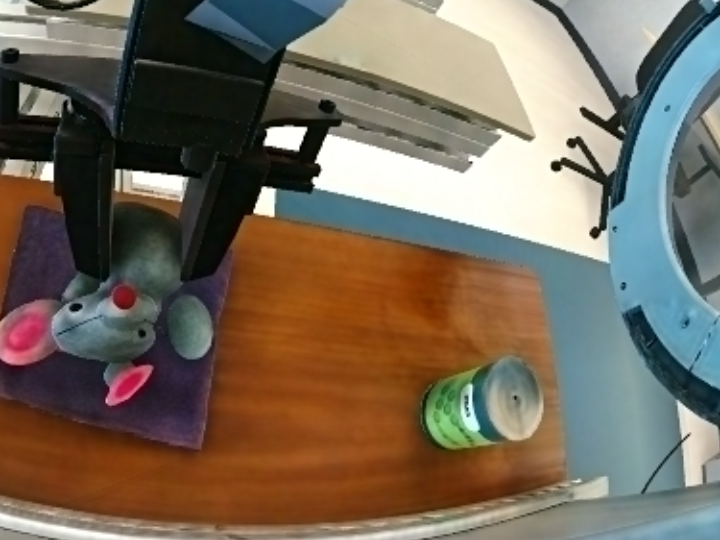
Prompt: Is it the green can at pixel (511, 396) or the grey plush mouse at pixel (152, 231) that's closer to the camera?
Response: The closer one is the grey plush mouse.

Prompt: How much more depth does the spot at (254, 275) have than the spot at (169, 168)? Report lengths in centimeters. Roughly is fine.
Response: By about 12 centimetres.

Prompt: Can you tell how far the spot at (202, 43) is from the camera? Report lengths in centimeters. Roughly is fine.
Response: I'd estimate 6 centimetres.

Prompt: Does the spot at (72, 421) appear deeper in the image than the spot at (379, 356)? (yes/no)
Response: No

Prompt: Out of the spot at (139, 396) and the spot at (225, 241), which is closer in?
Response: The spot at (225, 241), by the look of it.

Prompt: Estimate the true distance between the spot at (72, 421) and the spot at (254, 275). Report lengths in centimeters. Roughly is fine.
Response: The distance is about 12 centimetres.

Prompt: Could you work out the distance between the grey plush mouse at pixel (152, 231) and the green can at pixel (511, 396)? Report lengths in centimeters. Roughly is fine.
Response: Best guess: 18 centimetres.

